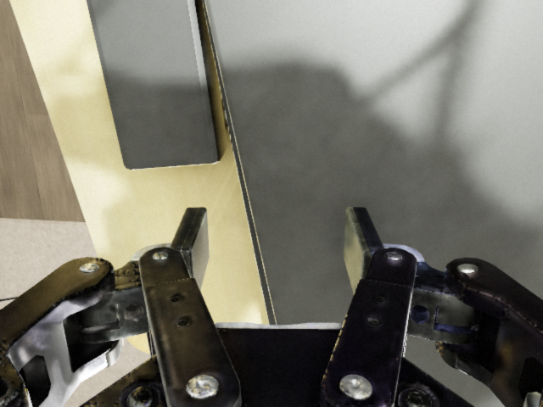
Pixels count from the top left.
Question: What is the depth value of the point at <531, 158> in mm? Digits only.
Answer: 194

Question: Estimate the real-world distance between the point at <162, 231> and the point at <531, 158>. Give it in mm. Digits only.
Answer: 250

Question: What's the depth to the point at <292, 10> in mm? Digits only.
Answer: 180

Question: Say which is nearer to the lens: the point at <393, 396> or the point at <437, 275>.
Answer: point at <393, 396>

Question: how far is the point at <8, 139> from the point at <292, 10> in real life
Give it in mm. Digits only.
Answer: 1570

